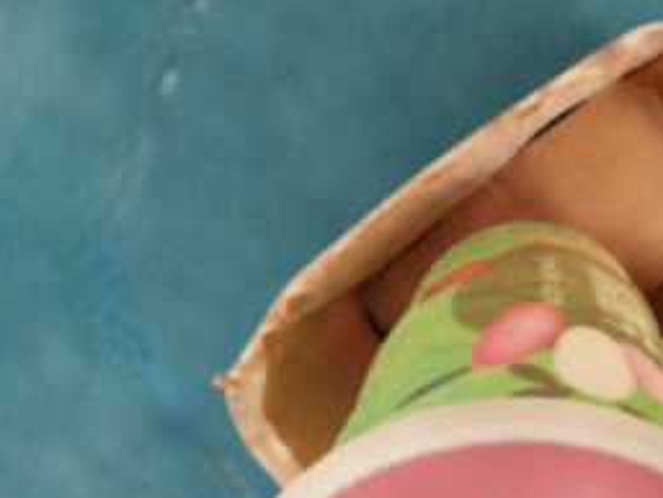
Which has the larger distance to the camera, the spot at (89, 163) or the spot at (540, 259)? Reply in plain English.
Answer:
Ranking the spot at (89, 163) and the spot at (540, 259) by depth, the farther comes out as the spot at (89, 163).
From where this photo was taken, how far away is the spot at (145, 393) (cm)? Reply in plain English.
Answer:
Along the camera's viewing axis, the spot at (145, 393) is 40.4 cm out.
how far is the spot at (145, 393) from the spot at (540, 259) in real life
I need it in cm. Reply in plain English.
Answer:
distance from the spot at (540, 259) to the spot at (145, 393) is roughly 20.3 cm
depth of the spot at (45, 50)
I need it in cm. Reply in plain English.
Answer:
The camera is separated from the spot at (45, 50) by 39.4 cm.
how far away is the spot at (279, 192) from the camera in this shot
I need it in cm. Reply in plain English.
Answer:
From the viewpoint of this photo, the spot at (279, 192) is 38.8 cm away.
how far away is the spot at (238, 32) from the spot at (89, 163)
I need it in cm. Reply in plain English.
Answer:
The distance of the spot at (89, 163) from the spot at (238, 32) is about 6.6 cm.
